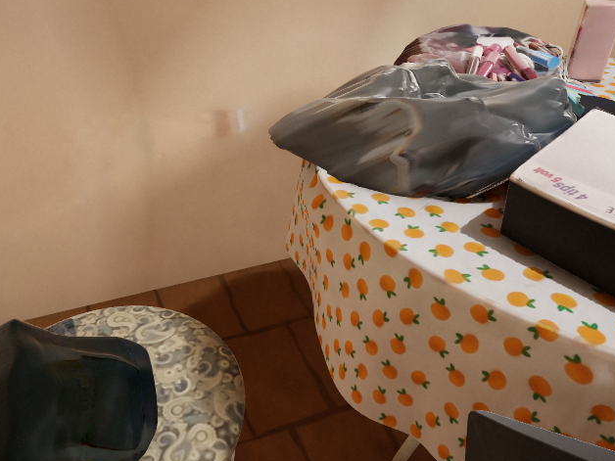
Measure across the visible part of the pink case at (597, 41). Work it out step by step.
Physical span: about 6.0 cm
Edge pixels: (574, 33), (612, 46)
Span in the image = sqrt((612 - 574)^2 + (46 - 33)^2) = 40 px
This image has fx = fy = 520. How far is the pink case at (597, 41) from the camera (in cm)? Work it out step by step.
Depth = focal length * physical span / span in the image = 520 * 6.0 / 40 = 78.0 cm
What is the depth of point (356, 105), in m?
0.553
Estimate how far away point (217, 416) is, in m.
0.700
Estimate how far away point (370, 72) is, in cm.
68.6
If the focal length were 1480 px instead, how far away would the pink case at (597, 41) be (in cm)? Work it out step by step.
Depth = focal length * physical span / span in the image = 1480 * 6.0 / 40 = 222.0 cm
